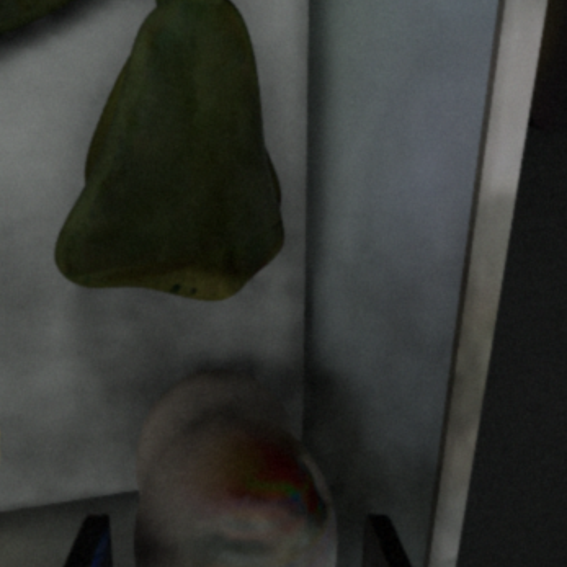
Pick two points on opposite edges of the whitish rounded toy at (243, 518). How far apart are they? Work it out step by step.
Actual size ≈ 5.7 cm
Edge pixels: (135, 518), (336, 518)
Apparent size = 336 - 135 = 201 px
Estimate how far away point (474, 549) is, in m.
1.579
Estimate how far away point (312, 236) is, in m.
0.214
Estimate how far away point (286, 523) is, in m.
0.147
